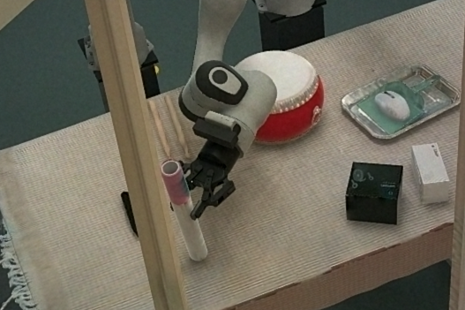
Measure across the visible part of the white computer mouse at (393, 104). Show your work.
Real span ≈ 5.8 cm
Edge pixels: (384, 114), (401, 97)
Span in the image = √((401 − 384)² + (114 − 97)²) = 24 px
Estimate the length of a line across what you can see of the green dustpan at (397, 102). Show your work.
Real span ≈ 20.2 cm
Edge pixels: (372, 120), (438, 76)
Span in the image = √((438 − 372)² + (120 − 76)²) = 79 px
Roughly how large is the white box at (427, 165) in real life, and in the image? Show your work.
Real span ≈ 13.5 cm
Edge pixels: (421, 145), (438, 202)
Span in the image = √((438 − 421)² + (202 − 145)²) = 59 px
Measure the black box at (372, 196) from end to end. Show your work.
Real span ≈ 12.8 cm
Edge pixels: (370, 222), (376, 163)
Span in the image = √((376 − 370)² + (222 − 163)²) = 59 px
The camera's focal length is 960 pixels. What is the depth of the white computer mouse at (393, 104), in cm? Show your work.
Distance from the camera = focal length × real span / span in the image = 960 × 5.8 / 24 = 232.0 cm
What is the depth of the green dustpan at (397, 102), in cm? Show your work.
Distance from the camera = focal length × real span / span in the image = 960 × 20.2 / 79 = 245.5 cm
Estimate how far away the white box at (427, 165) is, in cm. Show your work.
Distance from the camera = focal length × real span / span in the image = 960 × 13.5 / 59 = 219.7 cm
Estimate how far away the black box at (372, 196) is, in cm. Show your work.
Distance from the camera = focal length × real span / span in the image = 960 × 12.8 / 59 = 208.3 cm
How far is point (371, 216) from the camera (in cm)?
205.5
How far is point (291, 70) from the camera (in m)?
2.262
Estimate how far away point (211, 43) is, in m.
2.104
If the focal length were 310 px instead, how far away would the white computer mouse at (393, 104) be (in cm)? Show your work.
Distance from the camera = focal length × real span / span in the image = 310 × 5.8 / 24 = 74.9 cm
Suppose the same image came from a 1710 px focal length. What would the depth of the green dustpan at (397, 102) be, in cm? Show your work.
Distance from the camera = focal length × real span / span in the image = 1710 × 20.2 / 79 = 437.2 cm
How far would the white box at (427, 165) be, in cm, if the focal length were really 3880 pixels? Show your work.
Distance from the camera = focal length × real span / span in the image = 3880 × 13.5 / 59 = 887.8 cm
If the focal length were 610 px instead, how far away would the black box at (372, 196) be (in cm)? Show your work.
Distance from the camera = focal length × real span / span in the image = 610 × 12.8 / 59 = 132.3 cm
